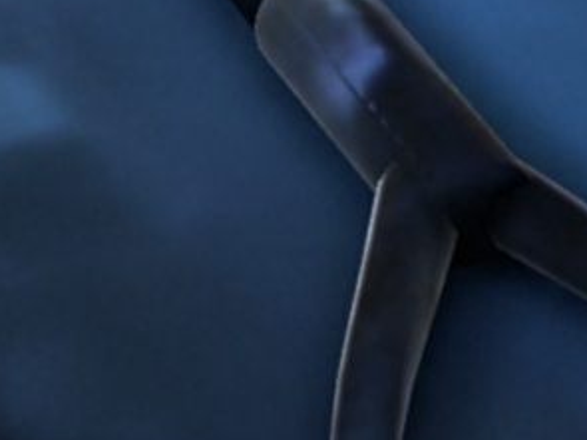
Prompt: How far is the spot at (584, 311) from me, looking through this camera? Tell me briefly.
Response: 1061 mm.

Prompt: What's the distance from my viewpoint to the spot at (96, 14)? Answer in a sentence.
Response: The camera is 1136 mm from the spot at (96, 14).

Prompt: is the spot at (134, 94) further away than 2000 mm from cam
(yes/no)
Response: No.

Prompt: Along the viewing direction, how far away is the spot at (498, 325)? Tell me briefly.
Response: Roughly 1055 mm from the viewpoint.

Prompt: From this vantage point, how far off is the spot at (64, 357)? Tell me briefly.
Response: Roughly 1042 mm from the viewpoint.

